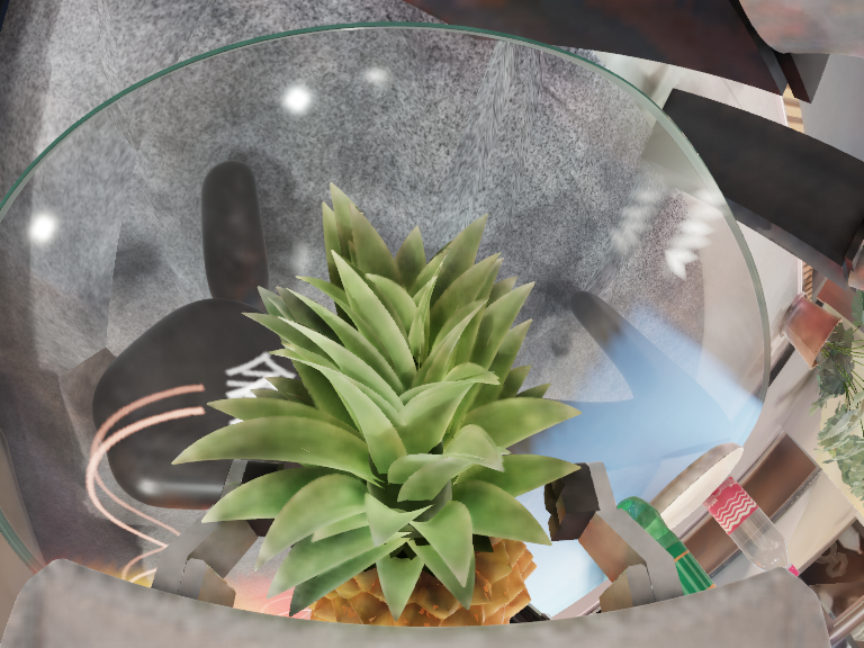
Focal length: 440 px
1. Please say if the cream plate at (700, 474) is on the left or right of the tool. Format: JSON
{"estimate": "right"}
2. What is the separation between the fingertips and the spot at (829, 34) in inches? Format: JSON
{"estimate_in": 9.1}
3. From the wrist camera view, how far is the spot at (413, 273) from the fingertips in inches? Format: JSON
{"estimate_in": 2.4}
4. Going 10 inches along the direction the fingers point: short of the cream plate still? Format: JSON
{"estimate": false}
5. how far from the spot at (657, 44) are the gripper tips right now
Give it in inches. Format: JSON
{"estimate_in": 10.8}
